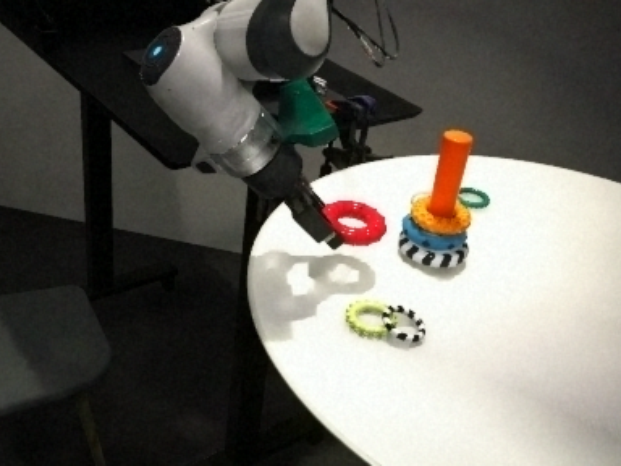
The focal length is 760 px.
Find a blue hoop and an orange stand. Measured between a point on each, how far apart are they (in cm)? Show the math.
Blue hoop: pixel (432, 241), depth ≈ 108.7 cm
Orange stand: pixel (443, 182), depth ≈ 106.8 cm
Difference in the image plane ≈ 8.5 cm
Depth difference = 108.7 - 106.8 = 1.9 cm
Straight-line distance = sqrt(difference in the image plane^2 + depth difference^2) = sqrt(8.5^2 + 1.9^2) = 8.7 cm
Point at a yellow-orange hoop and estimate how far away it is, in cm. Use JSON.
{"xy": [419, 217], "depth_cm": 109.2}
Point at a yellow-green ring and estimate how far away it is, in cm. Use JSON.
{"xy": [363, 306], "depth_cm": 99.8}
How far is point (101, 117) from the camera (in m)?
2.258
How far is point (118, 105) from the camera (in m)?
1.455
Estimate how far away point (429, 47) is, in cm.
249.8
